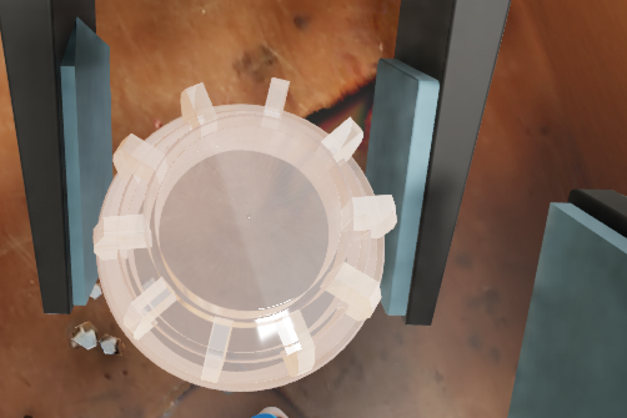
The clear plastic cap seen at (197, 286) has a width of 46 millimetres.
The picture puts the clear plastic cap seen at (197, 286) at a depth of 72 millimetres.
